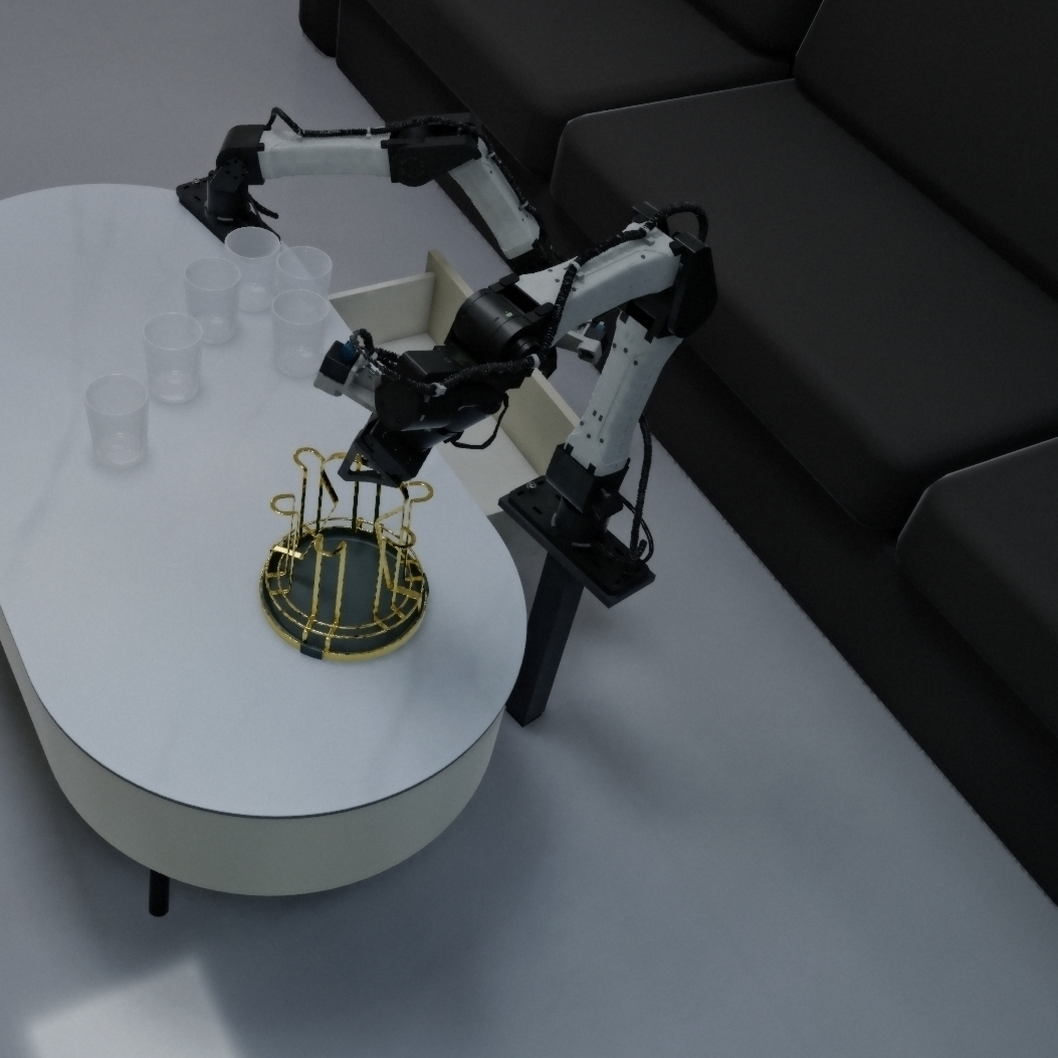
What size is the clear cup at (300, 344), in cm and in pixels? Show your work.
Physical size ≈ 11.9 cm
Edges: (300, 289), (300, 376)
Size in the image = 376 − 289 = 87 px
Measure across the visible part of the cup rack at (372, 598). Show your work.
Physical size ≈ 18.4 cm
Edges: (272, 547), (421, 568)
Size in the image = √((421 − 272)² + (568 − 547)²) = 150 px
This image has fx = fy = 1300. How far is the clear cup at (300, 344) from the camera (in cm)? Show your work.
Distance = focal length × physical size ÷ size in the image = 1300 × 11.9 ÷ 87 = 177.8 cm
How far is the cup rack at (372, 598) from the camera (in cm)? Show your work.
Distance = focal length × physical size ÷ size in the image = 1300 × 18.4 ÷ 150 = 159.5 cm
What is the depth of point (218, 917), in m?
1.678
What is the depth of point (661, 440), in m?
2.357
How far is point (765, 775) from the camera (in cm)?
192.0
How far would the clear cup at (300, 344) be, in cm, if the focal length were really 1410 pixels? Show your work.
Distance = focal length × physical size ÷ size in the image = 1410 × 11.9 ÷ 87 = 192.9 cm
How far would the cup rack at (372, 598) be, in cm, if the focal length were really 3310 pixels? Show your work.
Distance = focal length × physical size ÷ size in the image = 3310 × 18.4 ÷ 150 = 406.0 cm
